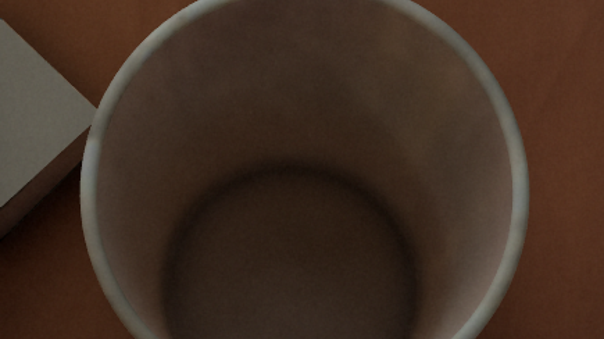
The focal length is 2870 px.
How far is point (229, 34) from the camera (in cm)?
59.5
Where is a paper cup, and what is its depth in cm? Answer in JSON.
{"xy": [281, 161], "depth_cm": 67.5}
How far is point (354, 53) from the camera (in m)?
0.609
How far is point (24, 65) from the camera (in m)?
0.662
